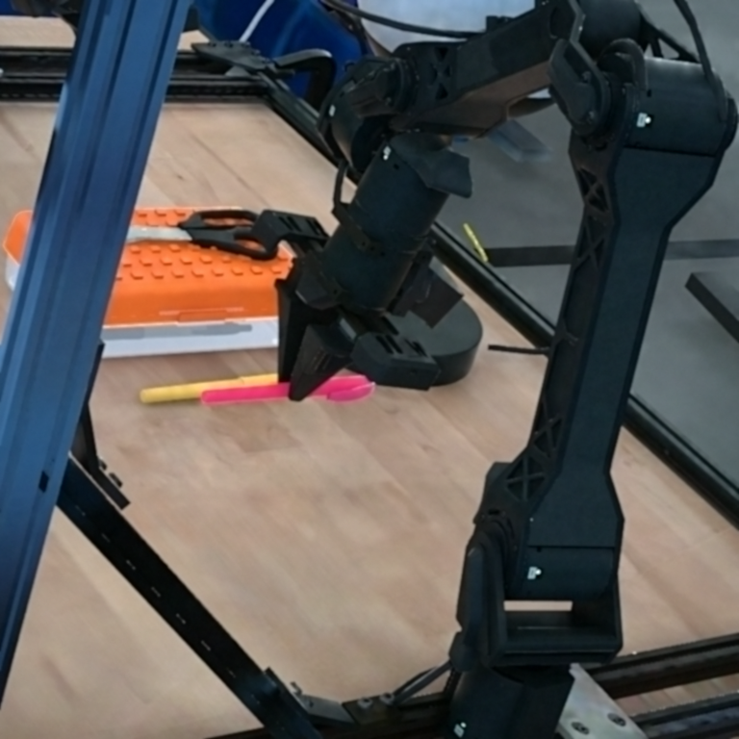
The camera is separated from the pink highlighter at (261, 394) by 4.9 ft.
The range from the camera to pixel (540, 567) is 4.0 ft.
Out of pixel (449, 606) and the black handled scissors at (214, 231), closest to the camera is pixel (449, 606).
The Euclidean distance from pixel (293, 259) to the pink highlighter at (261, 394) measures 0.3 ft.
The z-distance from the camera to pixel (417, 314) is 4.9 ft.
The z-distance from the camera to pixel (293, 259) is 4.9 ft.
